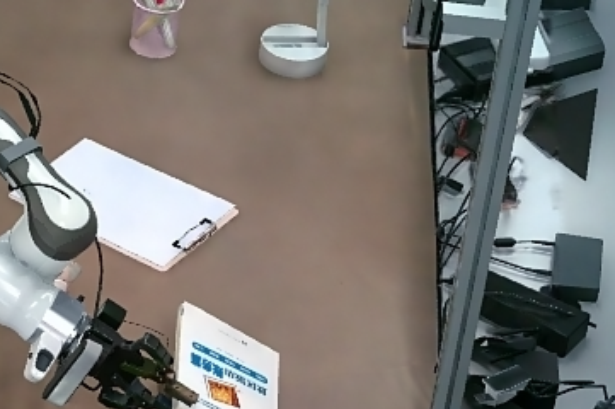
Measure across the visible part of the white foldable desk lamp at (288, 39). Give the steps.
Actual size ≈ 11.1 cm
Opposite edges: (261, 39), (325, 39)
Size in the image = 325 - 261 = 64 px
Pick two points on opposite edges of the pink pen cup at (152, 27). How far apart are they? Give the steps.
Actual size ≈ 7.5 cm
Opposite edges: (133, 26), (176, 30)
Size in the image = sqrt((176 - 133)^2 + (30 - 26)^2) = 43 px
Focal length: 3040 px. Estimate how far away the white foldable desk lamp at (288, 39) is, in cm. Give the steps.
Distance = focal length * actual size / size in the image = 3040 * 11.1 / 64 = 527.2 cm
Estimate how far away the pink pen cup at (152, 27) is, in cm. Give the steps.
Distance = focal length * actual size / size in the image = 3040 * 7.5 / 43 = 530.2 cm
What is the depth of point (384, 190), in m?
4.995
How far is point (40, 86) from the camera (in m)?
5.143
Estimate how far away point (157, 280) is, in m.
4.741
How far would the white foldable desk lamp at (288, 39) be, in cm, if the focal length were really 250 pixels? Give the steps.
Distance = focal length * actual size / size in the image = 250 * 11.1 / 64 = 43.4 cm
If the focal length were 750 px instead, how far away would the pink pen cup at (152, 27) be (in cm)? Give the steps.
Distance = focal length * actual size / size in the image = 750 * 7.5 / 43 = 130.8 cm
